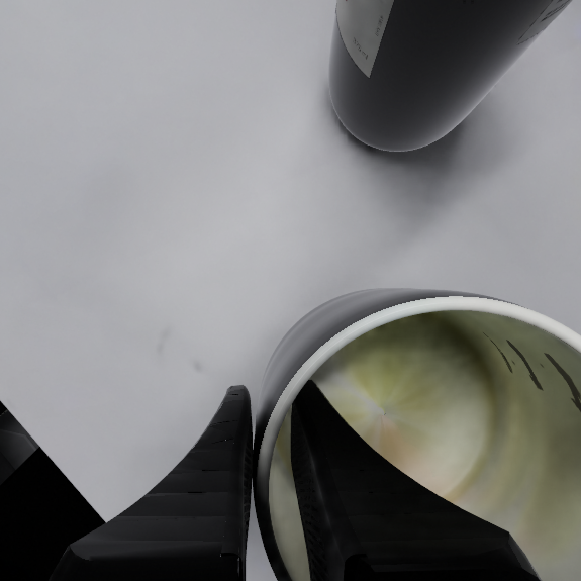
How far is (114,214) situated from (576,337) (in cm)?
17.8

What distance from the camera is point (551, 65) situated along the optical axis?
20.0 cm

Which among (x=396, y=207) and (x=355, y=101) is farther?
(x=396, y=207)

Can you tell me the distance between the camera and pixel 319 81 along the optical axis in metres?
0.201

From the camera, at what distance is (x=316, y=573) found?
0.079 meters

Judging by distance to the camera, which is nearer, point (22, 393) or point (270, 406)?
point (270, 406)

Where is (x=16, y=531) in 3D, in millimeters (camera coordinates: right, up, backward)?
(-321, -283, -487)

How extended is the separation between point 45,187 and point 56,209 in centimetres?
1.1

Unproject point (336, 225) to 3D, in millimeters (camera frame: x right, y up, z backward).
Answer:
(20, 28, -198)

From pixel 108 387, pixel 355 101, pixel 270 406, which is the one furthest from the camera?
pixel 108 387

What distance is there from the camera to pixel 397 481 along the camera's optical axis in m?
0.072

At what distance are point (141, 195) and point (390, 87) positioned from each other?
0.113m

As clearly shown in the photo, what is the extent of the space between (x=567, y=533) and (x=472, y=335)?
68 mm

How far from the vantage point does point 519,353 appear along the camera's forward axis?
134 mm

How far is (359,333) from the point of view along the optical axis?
0.091 meters

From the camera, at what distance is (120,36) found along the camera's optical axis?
20.3 centimetres

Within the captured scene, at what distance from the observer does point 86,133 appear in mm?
201

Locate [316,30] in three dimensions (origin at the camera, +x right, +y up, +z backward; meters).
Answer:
(0.011, 0.111, -0.202)

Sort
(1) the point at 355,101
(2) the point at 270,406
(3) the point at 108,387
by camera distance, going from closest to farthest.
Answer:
(2) the point at 270,406 → (1) the point at 355,101 → (3) the point at 108,387

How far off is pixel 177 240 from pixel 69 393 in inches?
3.36

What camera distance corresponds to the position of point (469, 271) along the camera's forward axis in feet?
0.645

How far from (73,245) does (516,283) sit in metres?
0.195

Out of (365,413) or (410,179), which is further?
(410,179)
